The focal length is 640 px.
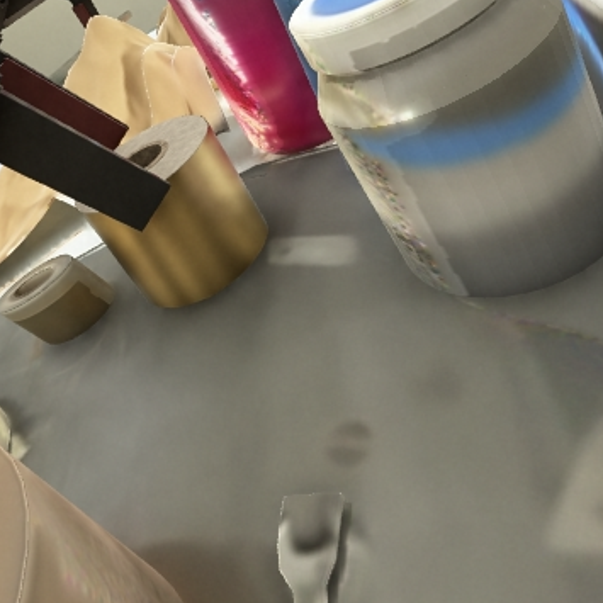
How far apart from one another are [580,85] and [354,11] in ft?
0.236

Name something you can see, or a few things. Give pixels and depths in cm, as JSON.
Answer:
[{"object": "blue lid jar", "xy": [481, 197], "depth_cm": 20.0}, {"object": "small tape roll", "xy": [60, 294], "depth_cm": 30.7}]

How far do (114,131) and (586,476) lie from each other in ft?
0.843

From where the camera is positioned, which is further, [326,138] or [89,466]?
[326,138]

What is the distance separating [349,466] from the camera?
204 millimetres

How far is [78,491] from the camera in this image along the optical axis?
244 millimetres

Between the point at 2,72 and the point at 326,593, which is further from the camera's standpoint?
the point at 2,72

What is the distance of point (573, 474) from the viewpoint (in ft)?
0.580

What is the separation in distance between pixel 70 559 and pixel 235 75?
26.2 cm

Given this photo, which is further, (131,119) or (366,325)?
(131,119)

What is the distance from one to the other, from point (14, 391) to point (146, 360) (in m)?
0.083

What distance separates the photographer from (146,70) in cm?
41.4

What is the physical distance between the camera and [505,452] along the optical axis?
18.8cm

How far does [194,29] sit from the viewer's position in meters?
0.317

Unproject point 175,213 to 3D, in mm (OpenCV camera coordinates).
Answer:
(-55, -39, 270)

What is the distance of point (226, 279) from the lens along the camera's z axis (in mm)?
296

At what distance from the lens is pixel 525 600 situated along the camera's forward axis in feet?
0.529

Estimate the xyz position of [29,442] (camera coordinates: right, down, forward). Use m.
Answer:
(-0.122, 0.063, 0.278)
